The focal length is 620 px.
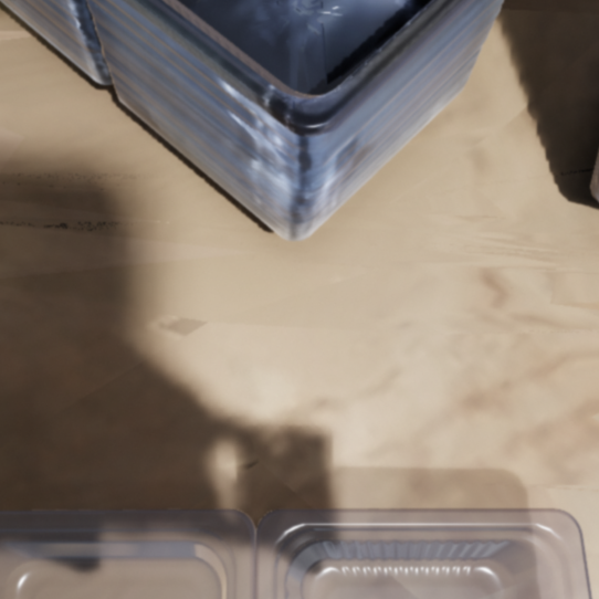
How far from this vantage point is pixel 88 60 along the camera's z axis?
252mm

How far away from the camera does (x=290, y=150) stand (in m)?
0.19

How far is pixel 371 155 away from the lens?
226mm

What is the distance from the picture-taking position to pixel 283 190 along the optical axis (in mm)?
209

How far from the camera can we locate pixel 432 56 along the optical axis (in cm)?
20.5

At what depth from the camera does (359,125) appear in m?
0.20

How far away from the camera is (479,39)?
23.2 cm

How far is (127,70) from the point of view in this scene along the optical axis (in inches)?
9.07
